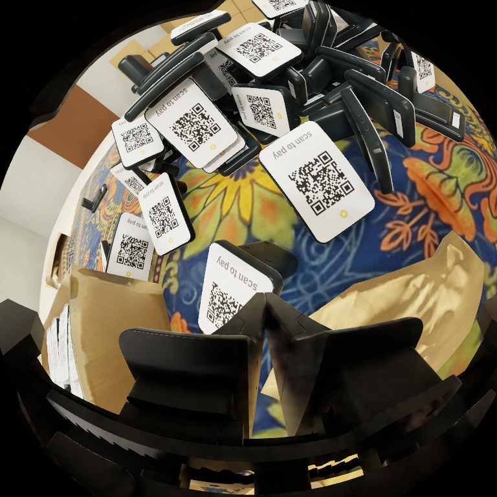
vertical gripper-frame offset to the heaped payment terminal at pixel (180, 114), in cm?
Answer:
I'd say 20.1 centimeters up.
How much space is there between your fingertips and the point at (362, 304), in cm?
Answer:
Around 13.6 centimeters to the point at (362, 304).
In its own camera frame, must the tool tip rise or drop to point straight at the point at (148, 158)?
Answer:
Needs to go up.
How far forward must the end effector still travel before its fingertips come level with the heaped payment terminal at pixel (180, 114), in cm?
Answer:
20.9 centimeters.
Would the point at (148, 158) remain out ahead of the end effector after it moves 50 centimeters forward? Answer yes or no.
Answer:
No
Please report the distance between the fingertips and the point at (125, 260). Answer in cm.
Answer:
37.3 centimeters away.
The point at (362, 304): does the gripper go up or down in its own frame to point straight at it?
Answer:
In the gripper frame, pointing straight at the point at (362, 304) requires the gripper to move down.
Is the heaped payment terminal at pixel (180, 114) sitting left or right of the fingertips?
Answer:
For the heaped payment terminal at pixel (180, 114), it's left.
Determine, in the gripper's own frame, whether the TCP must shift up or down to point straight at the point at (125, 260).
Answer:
For pointing at the point at (125, 260), the required vertical shift in the end effector's frame is down.
